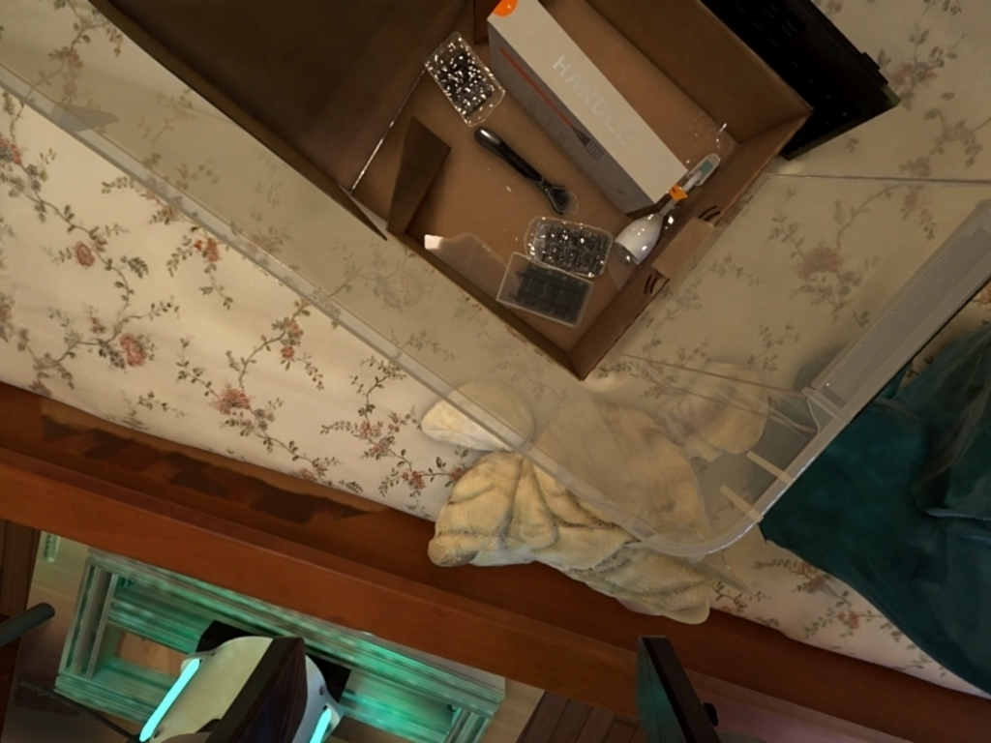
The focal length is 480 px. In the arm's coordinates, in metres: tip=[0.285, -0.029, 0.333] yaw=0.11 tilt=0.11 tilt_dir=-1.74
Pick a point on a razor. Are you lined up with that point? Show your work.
Razor: at (567, 204)
Where the gripper would land: (500, 349)
Error right in the picture ≈ 0.068 m
Error up in the picture ≈ 0.150 m
Picture right, in the arm's axes = (cos(yaw), sin(yaw)) = (cos(0.11), sin(0.11)) = (0.994, 0.110)
Picture up, in the arm's axes = (-sin(yaw), cos(yaw)) = (-0.110, 0.994)
Move = error right × picture right + error up × picture up = 0.068 × (0.994, 0.110) + 0.150 × (-0.110, 0.994) = (0.051, 0.157) m
New position = tip + move = (0.285, -0.029) + (0.051, 0.157) = (0.336, 0.128) m
Distance to move = √(0.051² + 0.157²) = 0.165 m
Lined up (within 0.02 m)? 0.165 ≥ 0.02, so no
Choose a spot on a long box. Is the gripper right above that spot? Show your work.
Long box: at (575, 82)
Where the gripper would land: (500, 349)
Error right in the picture ≈ 0.058 m
Error up in the picture ≈ 0.228 m
Picture right, in the arm's axes = (cos(yaw), sin(yaw)) = (cos(0.11), sin(0.11)) = (0.994, 0.110)
Picture up, in the arm's axes = (-sin(yaw), cos(yaw)) = (-0.110, 0.994)
Move = error right × picture right + error up × picture up = 0.058 × (0.994, 0.110) + 0.228 × (-0.110, 0.994) = (0.033, 0.233) m
New position = tip + move = (0.285, -0.029) + (0.033, 0.233) = (0.318, 0.204) m
Distance to move = √(0.033² + 0.233²) = 0.235 m
Lined up (within 0.02 m)? 0.235 ≥ 0.02, so no
